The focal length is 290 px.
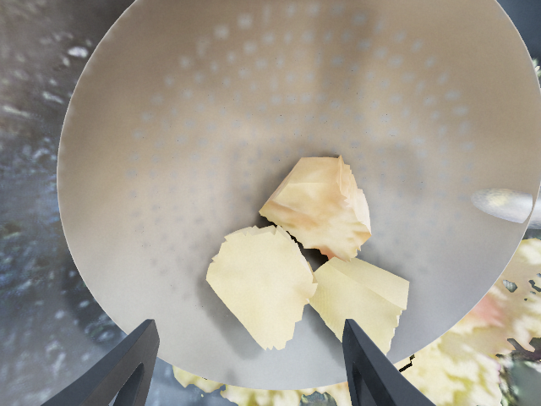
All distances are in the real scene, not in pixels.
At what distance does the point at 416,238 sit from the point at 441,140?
0.076 meters

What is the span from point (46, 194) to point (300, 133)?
225 mm

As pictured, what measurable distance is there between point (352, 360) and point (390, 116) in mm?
161

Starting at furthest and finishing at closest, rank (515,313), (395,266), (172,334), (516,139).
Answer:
(515,313) → (395,266) → (172,334) → (516,139)

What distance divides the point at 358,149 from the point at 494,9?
4.17 inches

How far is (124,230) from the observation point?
0.607 feet

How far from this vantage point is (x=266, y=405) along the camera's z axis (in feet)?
0.898

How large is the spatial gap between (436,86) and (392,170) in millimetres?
65

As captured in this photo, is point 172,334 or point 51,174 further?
point 51,174

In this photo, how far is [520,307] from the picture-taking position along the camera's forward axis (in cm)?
26.9

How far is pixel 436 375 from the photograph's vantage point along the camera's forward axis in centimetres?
27.4

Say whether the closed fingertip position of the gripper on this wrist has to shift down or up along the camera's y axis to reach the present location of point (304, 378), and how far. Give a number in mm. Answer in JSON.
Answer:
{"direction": "down", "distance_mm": 83}

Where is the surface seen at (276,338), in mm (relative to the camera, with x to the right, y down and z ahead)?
(4, 88, 190)

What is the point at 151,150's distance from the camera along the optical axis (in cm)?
18.1

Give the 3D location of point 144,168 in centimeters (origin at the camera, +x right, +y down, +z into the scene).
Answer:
(-7.9, -2.2, 18.4)

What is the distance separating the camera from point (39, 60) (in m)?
0.237

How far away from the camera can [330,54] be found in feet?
0.582

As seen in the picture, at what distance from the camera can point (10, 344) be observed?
22.0 centimetres

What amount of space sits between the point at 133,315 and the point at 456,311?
22.3 cm

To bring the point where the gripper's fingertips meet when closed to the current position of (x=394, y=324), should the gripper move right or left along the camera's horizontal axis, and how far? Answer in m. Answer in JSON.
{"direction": "right", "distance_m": 0.094}

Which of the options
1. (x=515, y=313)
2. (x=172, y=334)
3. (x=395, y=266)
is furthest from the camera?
(x=515, y=313)

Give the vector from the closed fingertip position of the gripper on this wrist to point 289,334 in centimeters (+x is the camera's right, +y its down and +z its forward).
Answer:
(2.1, 3.5, 7.4)

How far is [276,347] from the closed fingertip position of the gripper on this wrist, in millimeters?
84

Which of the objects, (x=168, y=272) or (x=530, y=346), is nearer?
(x=168, y=272)

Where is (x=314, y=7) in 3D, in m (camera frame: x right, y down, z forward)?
(0.023, -0.102, 0.152)

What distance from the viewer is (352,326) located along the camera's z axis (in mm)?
108

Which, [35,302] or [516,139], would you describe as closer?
[516,139]
